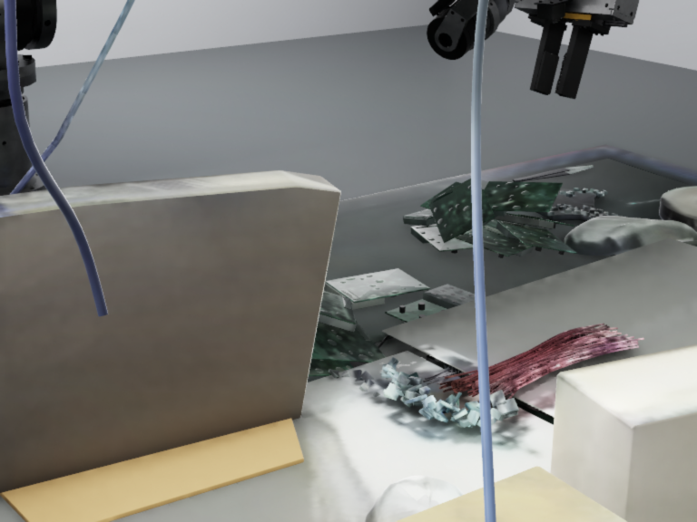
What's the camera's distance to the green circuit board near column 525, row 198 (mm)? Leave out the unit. 1205
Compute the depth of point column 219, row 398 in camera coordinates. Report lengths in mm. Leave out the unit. 776
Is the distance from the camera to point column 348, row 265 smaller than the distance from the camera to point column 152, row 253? no
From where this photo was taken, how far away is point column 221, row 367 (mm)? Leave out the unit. 761
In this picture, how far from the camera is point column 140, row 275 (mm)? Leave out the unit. 682
